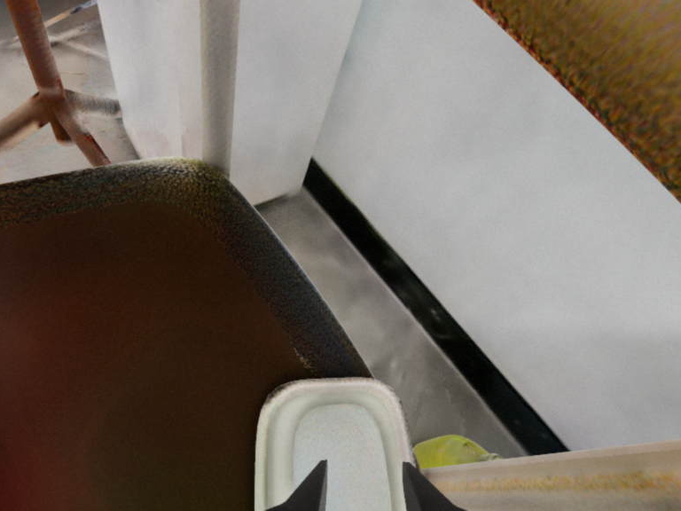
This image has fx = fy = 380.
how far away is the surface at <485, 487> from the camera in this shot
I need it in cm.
About 21 cm
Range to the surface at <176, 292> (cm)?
About 28 cm
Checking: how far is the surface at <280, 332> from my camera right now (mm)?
About 287 mm
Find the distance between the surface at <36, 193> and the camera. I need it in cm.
About 29 cm
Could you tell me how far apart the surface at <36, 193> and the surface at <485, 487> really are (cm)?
About 36 cm
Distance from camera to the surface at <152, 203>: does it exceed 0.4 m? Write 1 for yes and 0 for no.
0
